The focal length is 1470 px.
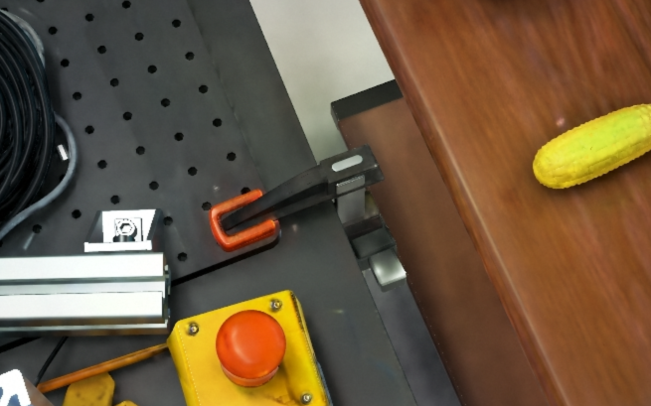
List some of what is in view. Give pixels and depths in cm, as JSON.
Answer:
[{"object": "yellow emergency stop box", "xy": [254, 384], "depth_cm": 79.4}, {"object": "yellow corn", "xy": [598, 135], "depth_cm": 87.9}, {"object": "clamp", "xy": [342, 181], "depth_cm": 87.8}]

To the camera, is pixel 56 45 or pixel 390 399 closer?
pixel 390 399

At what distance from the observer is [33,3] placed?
95.3 centimetres

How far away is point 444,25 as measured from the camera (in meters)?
0.94

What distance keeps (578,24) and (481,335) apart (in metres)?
0.69

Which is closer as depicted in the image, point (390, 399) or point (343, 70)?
point (390, 399)

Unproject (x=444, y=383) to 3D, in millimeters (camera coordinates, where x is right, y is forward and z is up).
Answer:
(133, 1638, -202)

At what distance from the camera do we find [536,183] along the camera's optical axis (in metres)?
0.90

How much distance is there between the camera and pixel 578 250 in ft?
2.91

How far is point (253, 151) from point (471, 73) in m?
0.15

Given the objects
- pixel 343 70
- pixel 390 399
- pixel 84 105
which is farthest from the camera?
pixel 343 70

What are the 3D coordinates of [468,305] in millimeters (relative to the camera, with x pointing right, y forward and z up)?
(156, 1597, -111)

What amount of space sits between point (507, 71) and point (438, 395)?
762 millimetres

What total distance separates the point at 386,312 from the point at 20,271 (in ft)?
2.84

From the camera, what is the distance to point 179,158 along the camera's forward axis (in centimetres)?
91.2

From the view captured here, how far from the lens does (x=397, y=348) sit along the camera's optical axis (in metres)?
1.65

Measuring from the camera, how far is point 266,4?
71.44 inches

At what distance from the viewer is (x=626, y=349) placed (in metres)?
0.86
